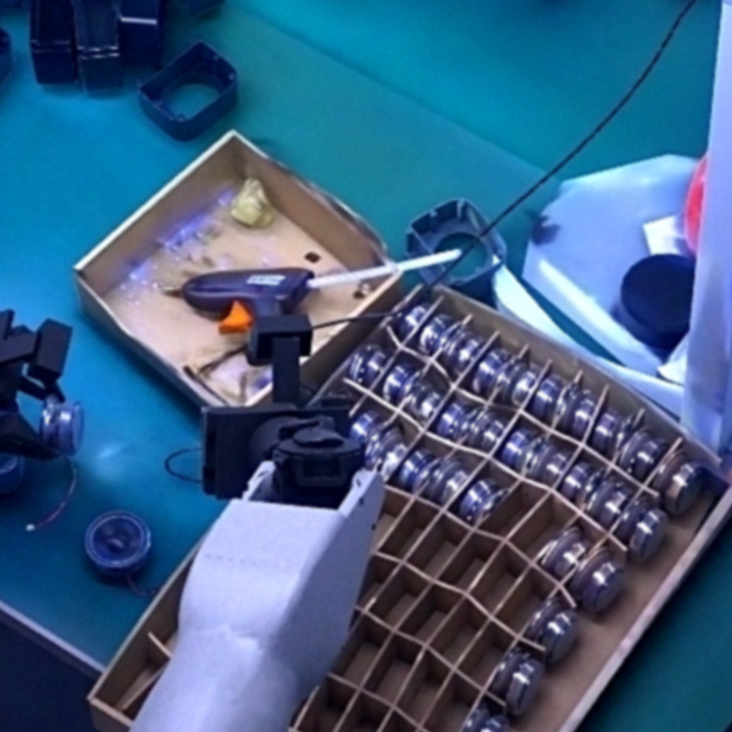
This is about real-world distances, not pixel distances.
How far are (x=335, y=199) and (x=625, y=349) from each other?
27.7 centimetres

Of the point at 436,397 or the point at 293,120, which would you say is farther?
the point at 293,120

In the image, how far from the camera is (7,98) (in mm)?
3008

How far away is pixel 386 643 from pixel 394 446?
0.18 m

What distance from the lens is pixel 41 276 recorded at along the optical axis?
290.6 cm

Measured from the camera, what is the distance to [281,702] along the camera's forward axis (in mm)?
2273

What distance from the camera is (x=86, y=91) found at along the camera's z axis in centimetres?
300.9

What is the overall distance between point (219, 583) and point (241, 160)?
2.262 ft

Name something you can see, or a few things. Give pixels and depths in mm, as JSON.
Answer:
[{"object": "heaped dark housing", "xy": [147, 0], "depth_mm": 2978}, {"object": "speaker driver", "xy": [59, 428], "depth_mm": 2704}]

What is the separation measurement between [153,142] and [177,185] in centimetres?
12.4

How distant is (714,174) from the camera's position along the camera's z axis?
8.028 feet

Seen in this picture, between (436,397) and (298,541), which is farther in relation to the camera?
(436,397)

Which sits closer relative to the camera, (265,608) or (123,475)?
(265,608)

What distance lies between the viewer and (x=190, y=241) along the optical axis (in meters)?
2.92

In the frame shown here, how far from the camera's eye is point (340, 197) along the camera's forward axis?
2939 mm

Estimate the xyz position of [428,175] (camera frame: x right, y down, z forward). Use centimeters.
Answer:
(5.5, -16.7, 294.9)

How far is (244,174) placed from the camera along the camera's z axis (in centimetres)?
293.0

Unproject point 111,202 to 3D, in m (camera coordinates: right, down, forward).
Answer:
(-0.223, -0.143, 2.944)
